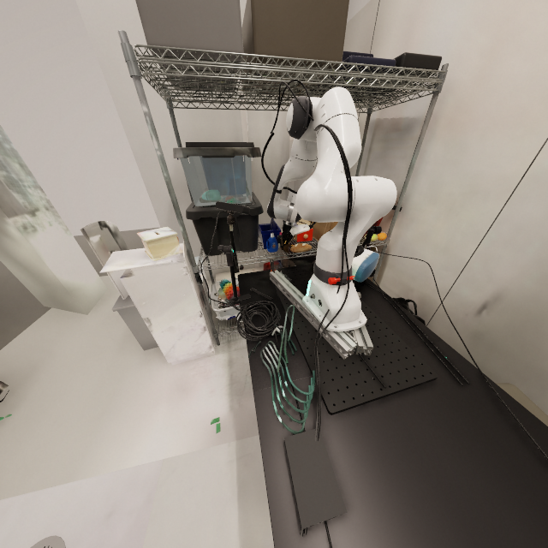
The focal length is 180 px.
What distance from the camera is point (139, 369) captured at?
1.30 metres

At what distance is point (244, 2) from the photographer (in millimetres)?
1242

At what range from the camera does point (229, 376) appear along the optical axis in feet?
4.08

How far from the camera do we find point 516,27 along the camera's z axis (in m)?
0.70

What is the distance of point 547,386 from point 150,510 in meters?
1.80

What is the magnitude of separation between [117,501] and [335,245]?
1.41 metres

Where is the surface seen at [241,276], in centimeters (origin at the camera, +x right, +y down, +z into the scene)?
(-16.4, 1.1, 89.6)

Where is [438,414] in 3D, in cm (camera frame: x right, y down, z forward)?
(37.2, 31.8, 40.8)

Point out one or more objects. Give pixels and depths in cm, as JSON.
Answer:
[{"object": "dark blue tray", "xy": [362, 59], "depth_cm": 77.7}, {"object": "dark lid", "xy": [235, 151], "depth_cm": 87.1}, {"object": "cream box", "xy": [163, 241], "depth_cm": 89.6}, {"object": "black case", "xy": [411, 62], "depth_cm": 81.8}]

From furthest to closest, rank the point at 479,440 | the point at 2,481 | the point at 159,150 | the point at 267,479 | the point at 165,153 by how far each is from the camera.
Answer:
the point at 165,153, the point at 2,481, the point at 159,150, the point at 479,440, the point at 267,479

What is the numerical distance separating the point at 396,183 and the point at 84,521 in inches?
94.35

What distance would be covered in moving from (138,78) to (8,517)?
1.84 meters

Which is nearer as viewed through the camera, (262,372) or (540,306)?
(262,372)

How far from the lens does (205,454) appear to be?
0.92 meters

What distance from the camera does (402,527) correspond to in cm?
28.6

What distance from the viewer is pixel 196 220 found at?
1020 millimetres

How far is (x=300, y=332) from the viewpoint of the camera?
58.8 centimetres

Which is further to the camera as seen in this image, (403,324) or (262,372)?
(403,324)
